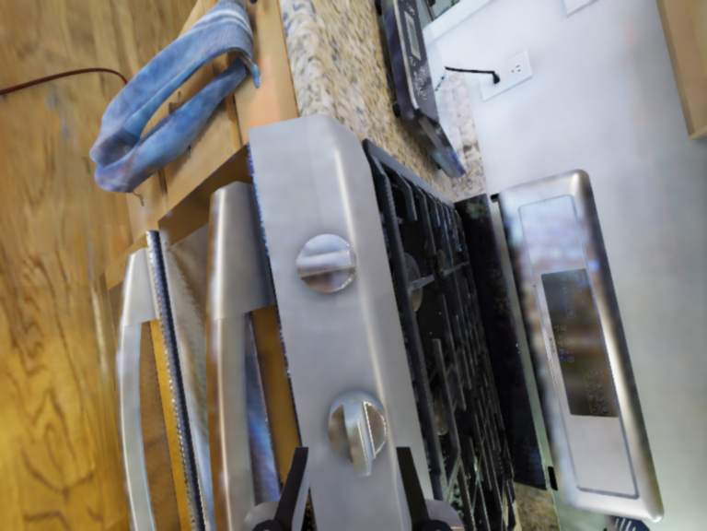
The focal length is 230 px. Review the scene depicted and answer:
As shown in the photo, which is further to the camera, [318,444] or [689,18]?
[689,18]

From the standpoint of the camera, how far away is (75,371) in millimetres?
643

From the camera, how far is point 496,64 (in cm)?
68.8

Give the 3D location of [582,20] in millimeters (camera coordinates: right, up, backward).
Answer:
(571, 610, -585)

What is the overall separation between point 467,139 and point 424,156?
306 mm

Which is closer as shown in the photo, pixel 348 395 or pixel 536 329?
pixel 348 395

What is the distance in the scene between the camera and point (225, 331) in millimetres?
184

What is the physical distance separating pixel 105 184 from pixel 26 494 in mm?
759

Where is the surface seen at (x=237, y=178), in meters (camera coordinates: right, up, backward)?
(-0.116, 0.088, -0.236)

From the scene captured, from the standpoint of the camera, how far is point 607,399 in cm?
50.2

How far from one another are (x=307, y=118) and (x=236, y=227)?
0.367ft

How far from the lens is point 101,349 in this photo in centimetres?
68.9

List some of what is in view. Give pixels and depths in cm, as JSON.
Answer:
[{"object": "blue towel", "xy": [123, 170], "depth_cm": 44.7}, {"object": "stove grate", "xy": [378, 160], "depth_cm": 26.2}, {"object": "black kitchen appliance", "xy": [424, 76], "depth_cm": 38.3}, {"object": "stove knob", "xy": [321, 259], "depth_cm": 15.9}]

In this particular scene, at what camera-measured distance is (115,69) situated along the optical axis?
829 mm

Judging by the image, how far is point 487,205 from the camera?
0.60 meters

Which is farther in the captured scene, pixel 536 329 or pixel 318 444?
pixel 536 329

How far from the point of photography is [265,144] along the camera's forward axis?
0.659ft

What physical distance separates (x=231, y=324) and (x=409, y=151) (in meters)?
0.41
